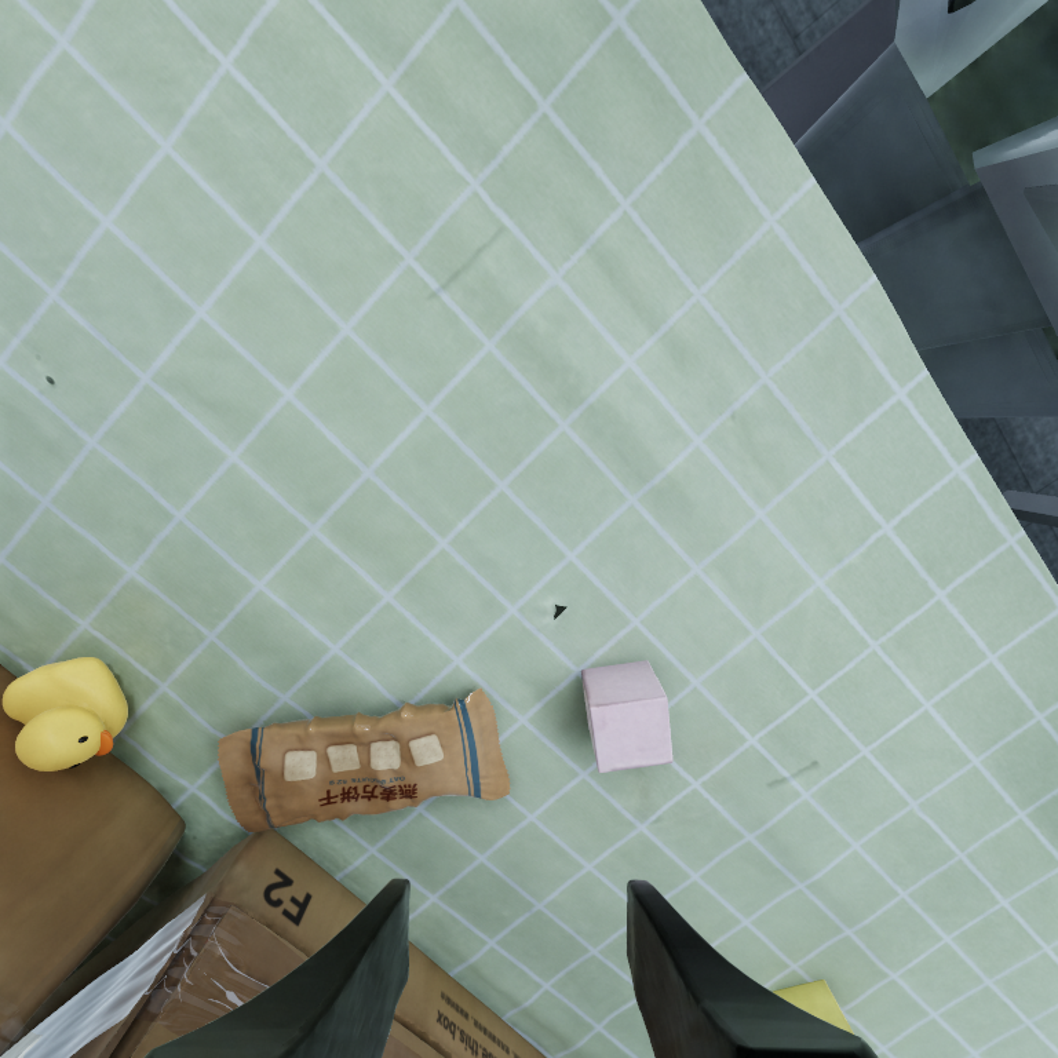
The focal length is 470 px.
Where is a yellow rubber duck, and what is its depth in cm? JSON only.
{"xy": [75, 703], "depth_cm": 21.8}
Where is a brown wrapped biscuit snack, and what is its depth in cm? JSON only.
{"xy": [371, 780], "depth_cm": 23.5}
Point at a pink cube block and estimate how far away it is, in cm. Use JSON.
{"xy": [621, 721], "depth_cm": 20.7}
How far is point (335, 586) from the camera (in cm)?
22.9
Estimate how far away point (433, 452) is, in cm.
21.5
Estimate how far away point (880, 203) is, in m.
0.414
